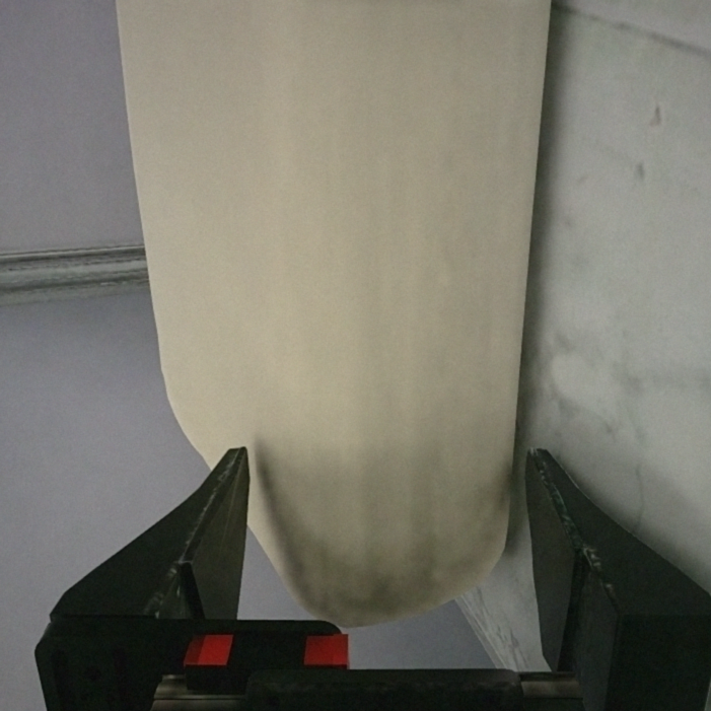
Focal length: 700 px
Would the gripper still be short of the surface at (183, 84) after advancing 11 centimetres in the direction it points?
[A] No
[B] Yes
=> [A] No
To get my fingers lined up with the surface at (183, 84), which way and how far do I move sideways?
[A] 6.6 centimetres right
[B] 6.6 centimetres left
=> [B] 6.6 centimetres left
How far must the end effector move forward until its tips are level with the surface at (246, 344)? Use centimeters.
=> 0.8 centimetres
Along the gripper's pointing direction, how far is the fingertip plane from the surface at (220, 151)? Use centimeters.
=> 2.1 centimetres
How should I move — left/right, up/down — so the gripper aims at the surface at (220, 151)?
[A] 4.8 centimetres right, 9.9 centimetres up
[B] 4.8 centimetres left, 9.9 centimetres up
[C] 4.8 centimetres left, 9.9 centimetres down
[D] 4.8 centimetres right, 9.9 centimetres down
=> [B] 4.8 centimetres left, 9.9 centimetres up
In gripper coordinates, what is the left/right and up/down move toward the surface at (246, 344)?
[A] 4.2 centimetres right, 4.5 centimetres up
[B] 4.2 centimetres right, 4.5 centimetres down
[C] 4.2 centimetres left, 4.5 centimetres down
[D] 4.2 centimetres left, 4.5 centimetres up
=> [D] 4.2 centimetres left, 4.5 centimetres up
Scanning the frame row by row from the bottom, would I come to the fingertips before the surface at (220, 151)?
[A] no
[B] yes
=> [B] yes
